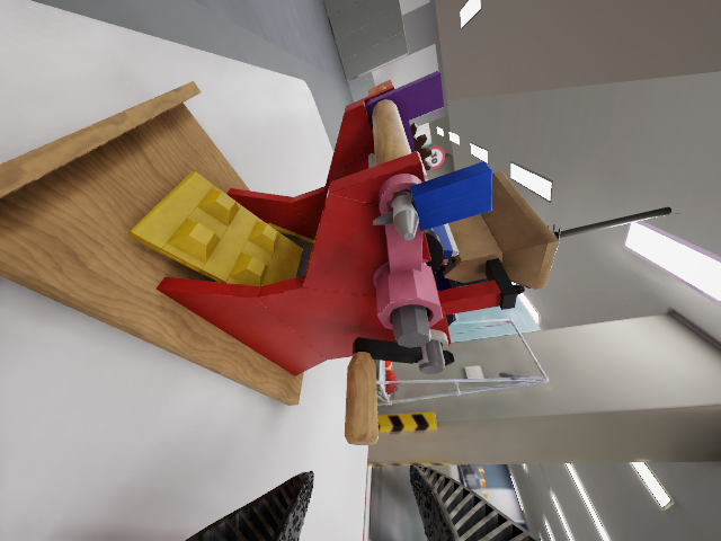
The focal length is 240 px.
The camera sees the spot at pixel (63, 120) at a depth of 13.6 cm.
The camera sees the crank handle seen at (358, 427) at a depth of 13.2 cm.
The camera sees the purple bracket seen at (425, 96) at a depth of 16.6 cm.
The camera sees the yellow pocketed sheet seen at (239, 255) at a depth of 18.6 cm.
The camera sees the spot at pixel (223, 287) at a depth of 15.5 cm.
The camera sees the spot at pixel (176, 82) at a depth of 21.5 cm.
